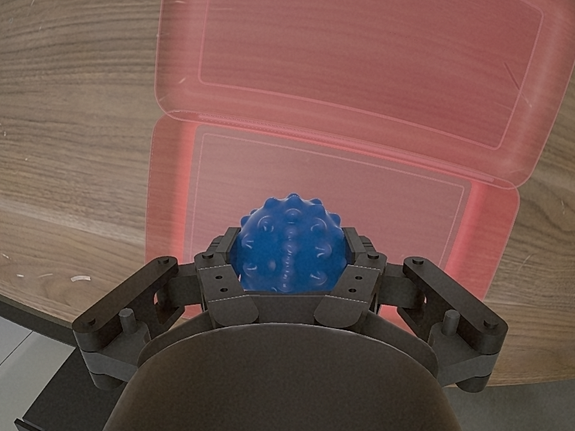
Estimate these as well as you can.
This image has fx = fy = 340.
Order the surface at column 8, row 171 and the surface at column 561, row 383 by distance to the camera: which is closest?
The surface at column 8, row 171.

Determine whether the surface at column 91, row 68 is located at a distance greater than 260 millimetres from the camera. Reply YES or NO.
NO.

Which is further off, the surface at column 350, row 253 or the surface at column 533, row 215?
The surface at column 533, row 215.

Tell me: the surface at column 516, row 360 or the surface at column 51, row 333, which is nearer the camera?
The surface at column 516, row 360.

